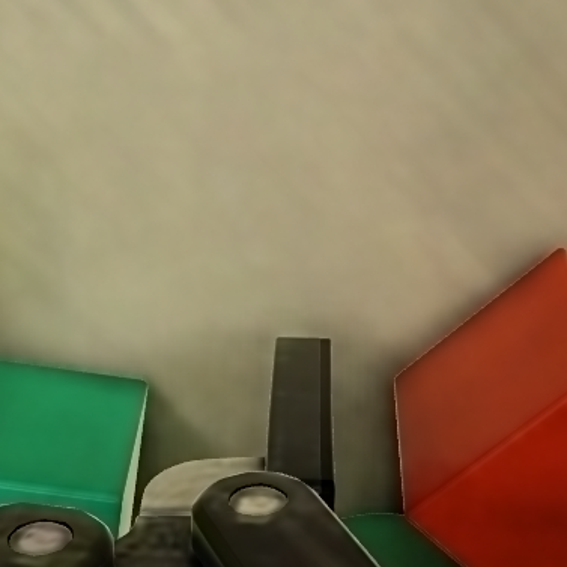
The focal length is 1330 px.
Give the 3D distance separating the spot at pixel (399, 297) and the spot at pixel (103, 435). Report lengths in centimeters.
4.1 cm
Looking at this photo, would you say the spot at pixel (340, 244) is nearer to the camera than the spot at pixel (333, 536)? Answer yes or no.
No
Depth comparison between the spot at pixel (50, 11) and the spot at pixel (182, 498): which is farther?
The spot at pixel (50, 11)
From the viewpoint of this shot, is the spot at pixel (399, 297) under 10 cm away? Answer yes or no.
No
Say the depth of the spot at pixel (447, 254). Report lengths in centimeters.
16.8 cm
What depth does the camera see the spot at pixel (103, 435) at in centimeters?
16.6 cm
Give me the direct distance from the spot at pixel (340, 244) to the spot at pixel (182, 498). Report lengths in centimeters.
4.9 cm
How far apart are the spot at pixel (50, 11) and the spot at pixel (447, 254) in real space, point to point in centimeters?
5.7 cm
